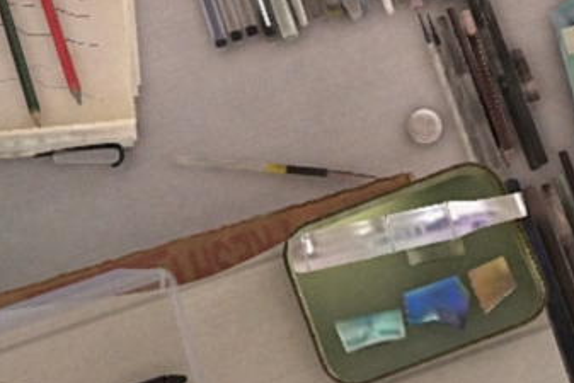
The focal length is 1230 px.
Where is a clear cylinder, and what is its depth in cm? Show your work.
Position in the image: (309, 256)
Endpoints: (291, 255), (524, 203)
Size in the image = √((524 - 291)² + (255 - 203)²) = 239 px
True size ≈ 9.9 cm
Depth = focal length · true size / size in the image = 1230 · 9.9 / 239 = 50.9 cm
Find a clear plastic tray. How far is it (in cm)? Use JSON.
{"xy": [154, 336], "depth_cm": 53.2}
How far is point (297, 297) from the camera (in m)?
0.511
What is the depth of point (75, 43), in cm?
72.6
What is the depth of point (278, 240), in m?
0.576
